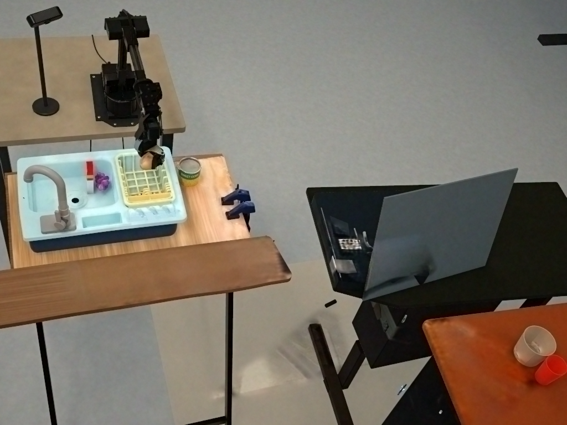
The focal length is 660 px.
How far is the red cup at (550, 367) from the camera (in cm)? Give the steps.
Real size ≈ 8.6 cm
Opposite edges: (534, 377), (564, 360)
Size in the image = √((564 − 534)² + (377 − 360)²) = 34 px
Depth = focal length × real size / size in the image = 660 × 8.6 / 34 = 166.9 cm
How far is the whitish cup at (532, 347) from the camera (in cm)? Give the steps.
Real size ≈ 10.6 cm
Opposite edges: (519, 361), (548, 332)
Size in the image = √((548 − 519)² + (361 − 332)²) = 41 px
Depth = focal length × real size / size in the image = 660 × 10.6 / 41 = 170.6 cm
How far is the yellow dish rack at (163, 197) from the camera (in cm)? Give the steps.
Real size ≈ 13.1 cm
Opposite edges: (119, 183), (169, 173)
Size in the image = √((169 − 119)² + (183 − 173)²) = 51 px
Depth = focal length × real size / size in the image = 660 × 13.1 / 51 = 169.5 cm
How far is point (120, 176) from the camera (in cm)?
167.8
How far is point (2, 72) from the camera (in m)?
2.008
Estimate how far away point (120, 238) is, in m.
1.631
